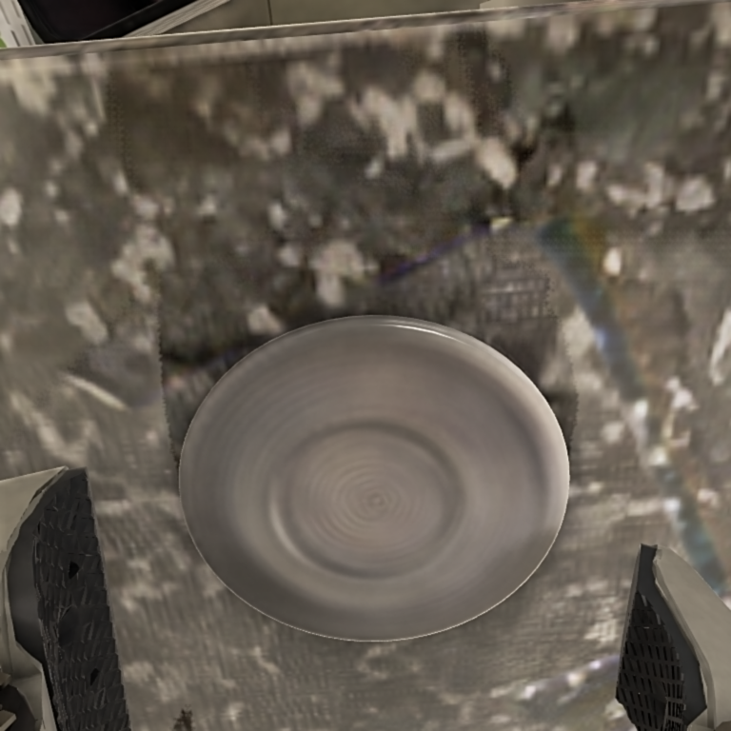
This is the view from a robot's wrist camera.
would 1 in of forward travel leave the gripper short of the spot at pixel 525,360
no
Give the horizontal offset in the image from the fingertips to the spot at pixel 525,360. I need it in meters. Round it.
0.03 m to the right to line up with the spot at pixel 525,360.
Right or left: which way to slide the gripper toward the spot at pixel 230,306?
Left!
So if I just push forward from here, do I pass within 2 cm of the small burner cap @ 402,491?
yes
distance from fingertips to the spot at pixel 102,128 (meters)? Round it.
The gap is 0.08 m.
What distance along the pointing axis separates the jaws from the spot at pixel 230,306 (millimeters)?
12 mm from the fingertips.
